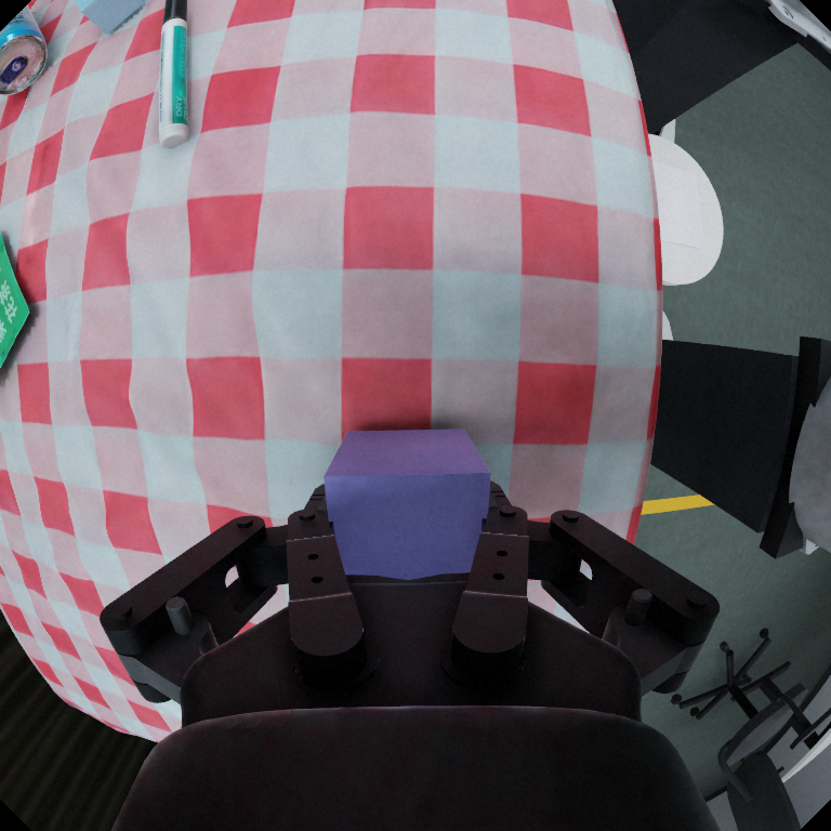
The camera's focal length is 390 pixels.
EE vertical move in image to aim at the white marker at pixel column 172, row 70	Up.
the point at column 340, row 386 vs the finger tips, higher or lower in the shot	Higher.
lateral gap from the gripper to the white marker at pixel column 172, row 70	Left by 127 millimeters.
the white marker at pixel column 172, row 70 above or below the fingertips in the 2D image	Above.
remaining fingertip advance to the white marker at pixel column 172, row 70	20 millimeters.
